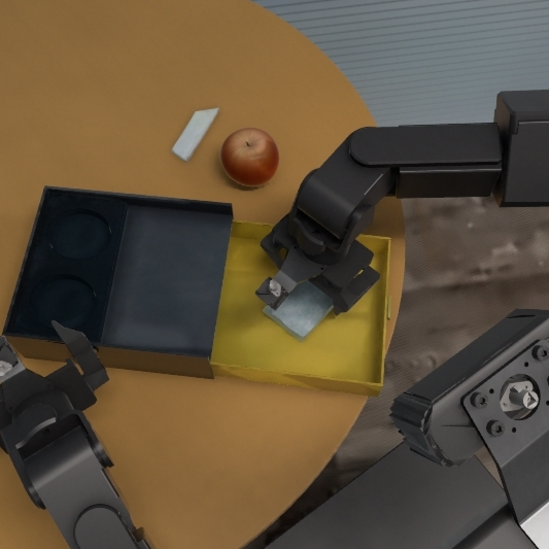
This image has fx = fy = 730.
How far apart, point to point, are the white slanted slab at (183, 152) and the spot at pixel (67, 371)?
~42.6 cm.
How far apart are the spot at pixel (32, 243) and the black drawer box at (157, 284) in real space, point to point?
~16.3 cm.
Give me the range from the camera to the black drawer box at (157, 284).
~88.8 cm.
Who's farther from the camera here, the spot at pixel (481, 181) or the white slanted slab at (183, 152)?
The white slanted slab at (183, 152).
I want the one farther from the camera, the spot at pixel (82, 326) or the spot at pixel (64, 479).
The spot at pixel (82, 326).
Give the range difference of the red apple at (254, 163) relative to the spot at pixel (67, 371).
~24.4 cm.
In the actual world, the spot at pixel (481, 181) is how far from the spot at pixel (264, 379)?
~34.1 cm.
